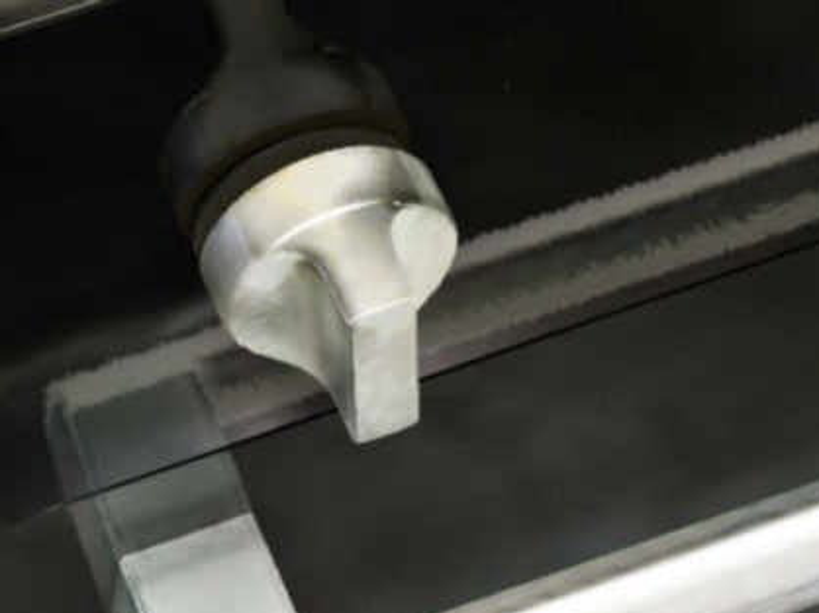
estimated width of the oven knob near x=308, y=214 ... 3.7 cm
